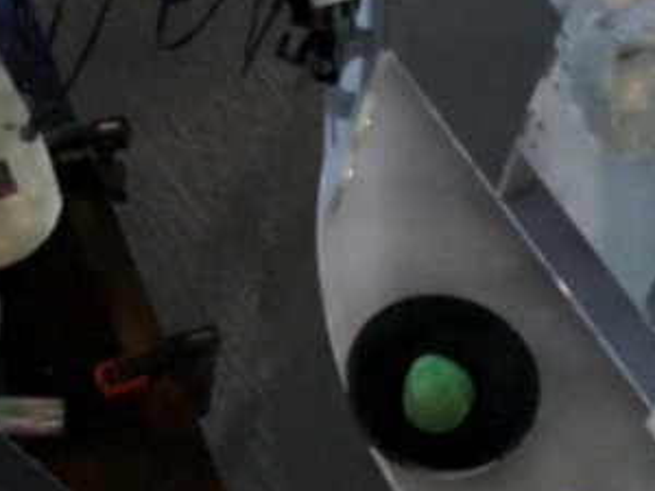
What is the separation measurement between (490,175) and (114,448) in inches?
18.10

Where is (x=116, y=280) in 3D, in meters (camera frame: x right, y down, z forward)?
(-0.176, 0.029, 2.789)

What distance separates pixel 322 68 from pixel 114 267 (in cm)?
25.9

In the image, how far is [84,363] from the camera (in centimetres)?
273.3

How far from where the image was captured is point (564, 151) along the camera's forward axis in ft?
9.135

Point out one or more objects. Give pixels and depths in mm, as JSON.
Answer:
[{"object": "green toy food", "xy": [439, 385], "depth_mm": 2862}]

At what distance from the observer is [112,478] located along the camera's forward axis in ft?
8.867

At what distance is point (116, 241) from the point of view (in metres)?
2.806

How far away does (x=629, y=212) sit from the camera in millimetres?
2734

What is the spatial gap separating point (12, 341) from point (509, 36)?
587mm

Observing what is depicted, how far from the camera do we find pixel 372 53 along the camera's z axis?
8.884 ft

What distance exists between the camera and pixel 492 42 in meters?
3.027

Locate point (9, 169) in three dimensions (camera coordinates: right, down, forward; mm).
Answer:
(-223, -54, 2341)

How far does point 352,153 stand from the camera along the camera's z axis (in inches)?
110.55
